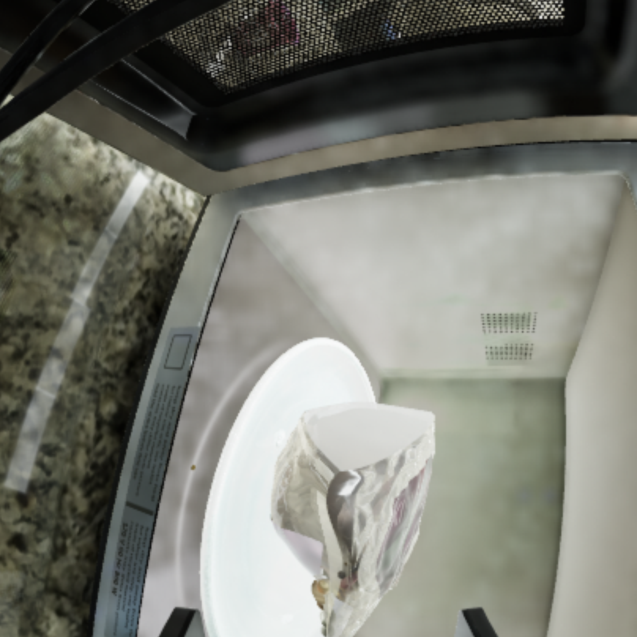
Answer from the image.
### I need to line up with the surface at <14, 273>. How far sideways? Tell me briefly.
It's 14.3 centimetres to the left.

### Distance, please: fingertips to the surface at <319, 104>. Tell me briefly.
approx 19.2 centimetres

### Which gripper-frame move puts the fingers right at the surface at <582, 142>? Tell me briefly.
About 12.2 centimetres to the right, 18.4 centimetres up and 4.5 centimetres forward.

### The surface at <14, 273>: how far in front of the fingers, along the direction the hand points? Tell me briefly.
3.7 centimetres forward.

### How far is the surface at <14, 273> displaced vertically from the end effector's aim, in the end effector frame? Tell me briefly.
Should be 12.0 centimetres up.

